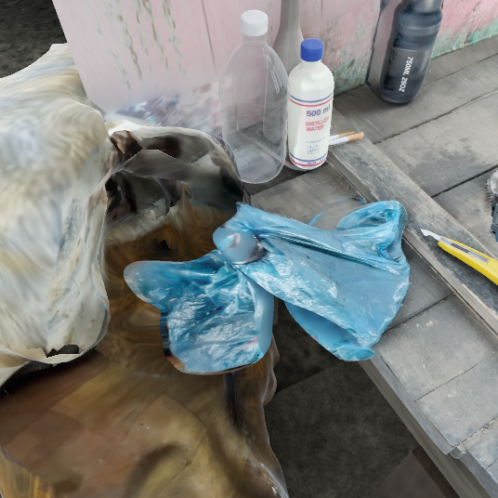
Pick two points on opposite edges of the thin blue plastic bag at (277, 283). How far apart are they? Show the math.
True size ≈ 34.4 cm
Opposite edges: (136, 296), (410, 271)
Size in the image = sqrt((410 - 136)^2 + (296 - 271)^2) = 275 px
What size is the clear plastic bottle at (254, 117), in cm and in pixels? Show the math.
True size ≈ 20.7 cm
Opposite edges: (254, 36), (254, 182)
Size in the image = 182 - 36 = 146 px
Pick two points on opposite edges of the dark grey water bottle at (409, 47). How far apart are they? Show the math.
True size ≈ 7.8 cm
Opposite edges: (386, 42), (432, 52)
Size in the image = sqrt((432 - 386)^2 + (52 - 42)^2) = 47 px
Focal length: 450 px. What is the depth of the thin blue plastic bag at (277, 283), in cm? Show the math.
Depth = focal length * true size / size in the image = 450 * 34.4 / 275 = 56.3 cm
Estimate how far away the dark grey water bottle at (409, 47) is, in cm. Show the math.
Depth = focal length * true size / size in the image = 450 * 7.8 / 47 = 74.7 cm
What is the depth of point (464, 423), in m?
0.473
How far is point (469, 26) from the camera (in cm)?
90.3
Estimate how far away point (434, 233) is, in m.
0.598
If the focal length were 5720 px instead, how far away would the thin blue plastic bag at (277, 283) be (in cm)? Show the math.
Depth = focal length * true size / size in the image = 5720 * 34.4 / 275 = 715.5 cm
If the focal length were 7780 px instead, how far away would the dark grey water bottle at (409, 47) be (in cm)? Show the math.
Depth = focal length * true size / size in the image = 7780 * 7.8 / 47 = 1291.1 cm
